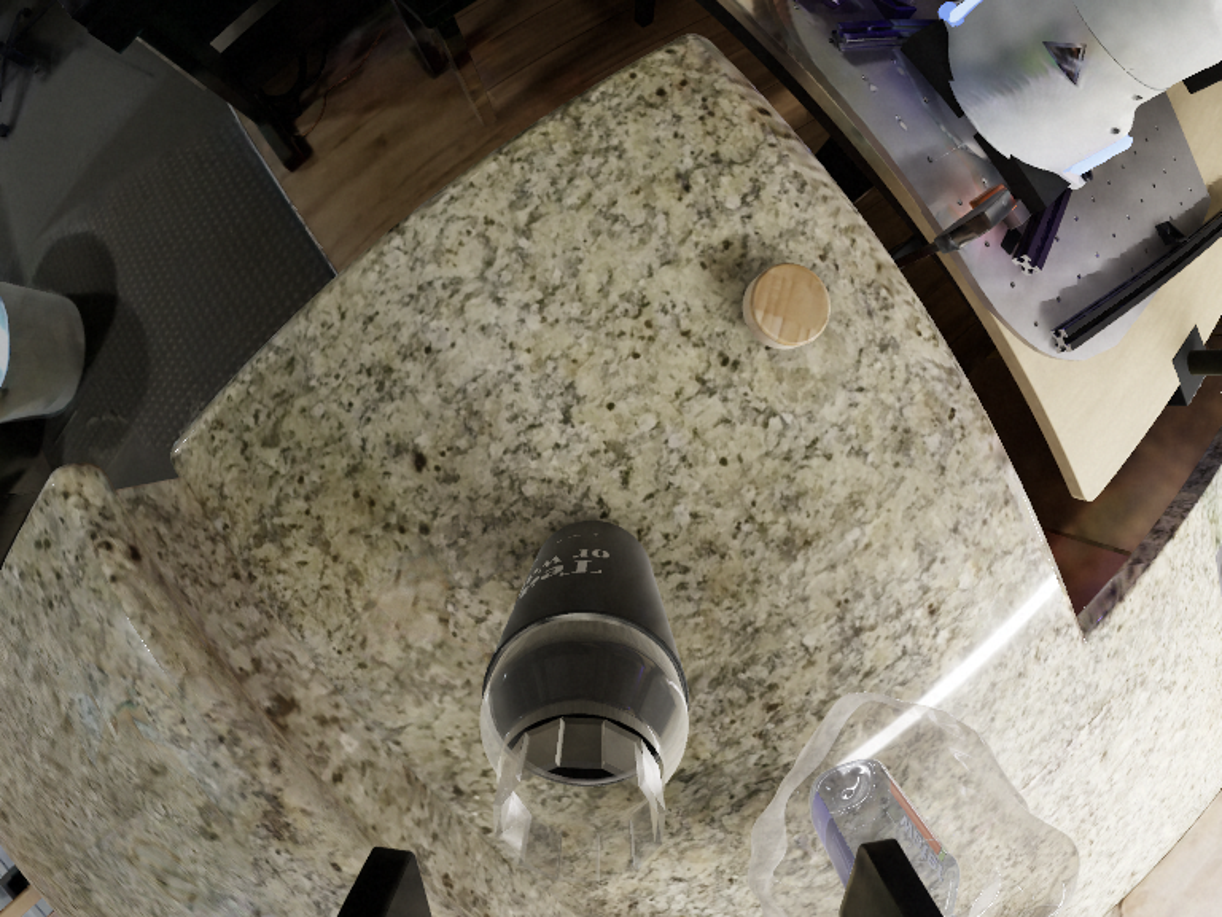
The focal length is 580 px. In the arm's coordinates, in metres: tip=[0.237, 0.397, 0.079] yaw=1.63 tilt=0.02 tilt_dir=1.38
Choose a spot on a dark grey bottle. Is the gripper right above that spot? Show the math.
Dark grey bottle: pixel (605, 678)
Going straight down, the gripper lands at: (627, 773)
Gap right in the picture ≈ -0.004 m
Gap up in the picture ≈ 0.009 m
Picture right, in the arm's axes = (cos(yaw), sin(yaw)) = (cos(1.63), sin(1.63)) = (-0.059, 0.998)
Picture up, in the arm's axes = (-sin(yaw), cos(yaw)) = (-0.998, -0.059)
Move = gap right * picture right + gap up * picture up = -0.004 * (-0.059, 0.998) + 0.009 * (-0.998, -0.059) = (-0.009, -0.005) m
Target = tip + move = (0.237, 0.397) + (-0.009, -0.005) = (0.228, 0.392) m
Distance to move = sqrt((-0.009)^2 + (-0.005)^2) = 0.010 m
Lined up (within 0.02 m)? 0.010 < 0.02, so yes
